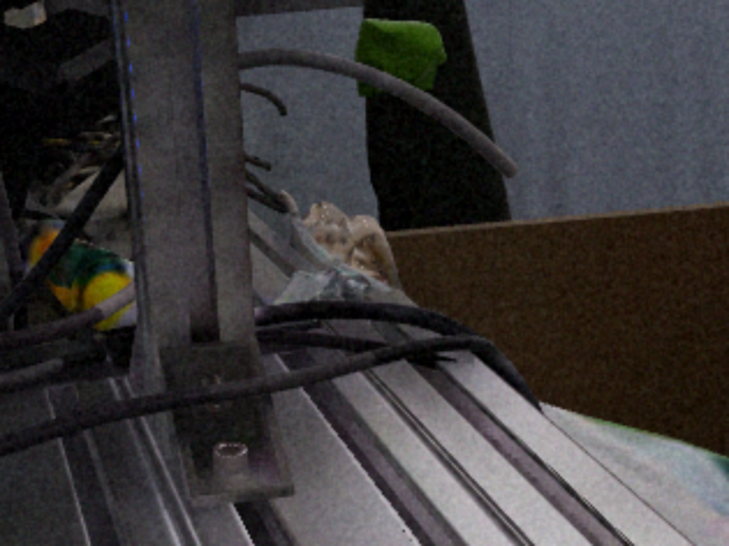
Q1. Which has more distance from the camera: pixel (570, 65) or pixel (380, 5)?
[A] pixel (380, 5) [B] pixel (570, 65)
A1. B

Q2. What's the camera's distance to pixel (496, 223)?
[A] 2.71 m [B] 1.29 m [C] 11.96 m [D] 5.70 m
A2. B

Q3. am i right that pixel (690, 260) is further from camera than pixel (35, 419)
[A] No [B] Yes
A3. B

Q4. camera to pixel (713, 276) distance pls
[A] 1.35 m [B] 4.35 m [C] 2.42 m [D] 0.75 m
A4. A

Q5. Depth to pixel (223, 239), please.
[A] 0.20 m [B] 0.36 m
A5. B

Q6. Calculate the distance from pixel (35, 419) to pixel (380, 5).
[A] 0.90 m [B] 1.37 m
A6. A

